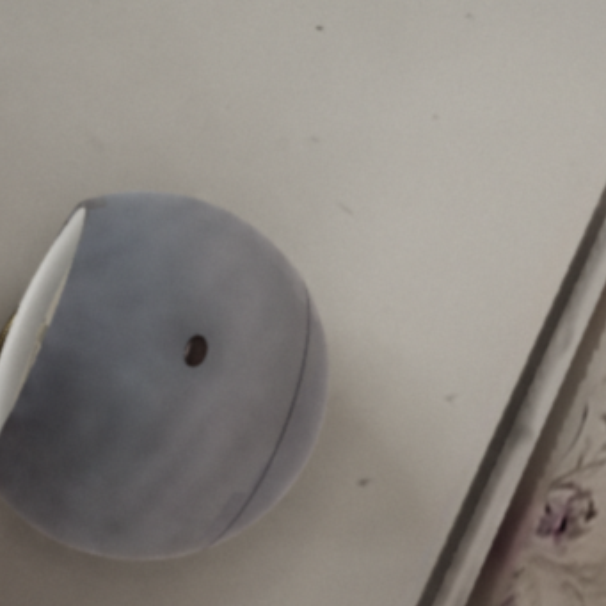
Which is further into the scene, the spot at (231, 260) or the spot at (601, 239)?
the spot at (601, 239)
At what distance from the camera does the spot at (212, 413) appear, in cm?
16.3 cm
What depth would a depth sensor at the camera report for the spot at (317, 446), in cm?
26.1 cm
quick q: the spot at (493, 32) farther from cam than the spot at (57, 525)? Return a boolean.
true
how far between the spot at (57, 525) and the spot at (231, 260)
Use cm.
6.8 cm
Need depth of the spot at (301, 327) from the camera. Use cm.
18.2 cm
